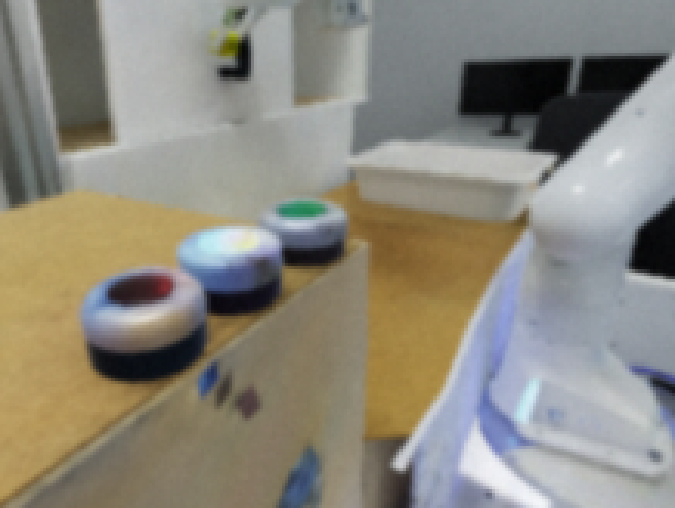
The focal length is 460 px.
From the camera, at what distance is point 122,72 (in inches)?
25.12

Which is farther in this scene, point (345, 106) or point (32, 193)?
point (345, 106)

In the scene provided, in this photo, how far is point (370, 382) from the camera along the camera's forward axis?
0.579 metres

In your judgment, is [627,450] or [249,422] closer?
[249,422]

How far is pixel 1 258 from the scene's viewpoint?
363 mm

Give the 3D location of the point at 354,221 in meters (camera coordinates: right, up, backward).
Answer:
(0.013, 0.078, -1.074)

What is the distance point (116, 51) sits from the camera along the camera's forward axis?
0.620 m

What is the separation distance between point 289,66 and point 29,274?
32.44 inches

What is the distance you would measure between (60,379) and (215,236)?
131 mm

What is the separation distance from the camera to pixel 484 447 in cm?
78.5

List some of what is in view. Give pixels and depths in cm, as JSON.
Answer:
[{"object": "green-topped button", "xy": [304, 233], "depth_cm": 34.6}, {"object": "white button", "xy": [236, 277], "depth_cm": 28.2}, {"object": "white bin", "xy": [496, 171], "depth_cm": 128.3}]

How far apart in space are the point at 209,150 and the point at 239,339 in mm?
623

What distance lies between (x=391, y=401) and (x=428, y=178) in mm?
648

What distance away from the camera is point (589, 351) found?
0.745 metres

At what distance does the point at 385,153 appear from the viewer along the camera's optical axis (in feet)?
4.451

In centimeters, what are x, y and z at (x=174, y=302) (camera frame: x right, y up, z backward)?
(-9.0, -2.5, -23.5)

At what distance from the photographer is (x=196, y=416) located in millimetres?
255
